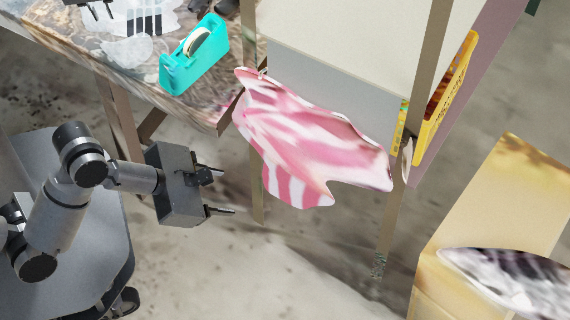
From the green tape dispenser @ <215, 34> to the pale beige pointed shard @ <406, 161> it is two feet.
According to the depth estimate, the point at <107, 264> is nine feet from the camera.
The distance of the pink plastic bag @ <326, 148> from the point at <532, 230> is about two feet.
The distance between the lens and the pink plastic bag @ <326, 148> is seven feet.
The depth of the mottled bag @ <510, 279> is seven feet.
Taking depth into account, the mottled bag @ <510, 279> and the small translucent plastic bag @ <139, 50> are four feet apart.
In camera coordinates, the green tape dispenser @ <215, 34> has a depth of eight feet.
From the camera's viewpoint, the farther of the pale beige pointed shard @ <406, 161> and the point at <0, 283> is the point at <0, 283>.
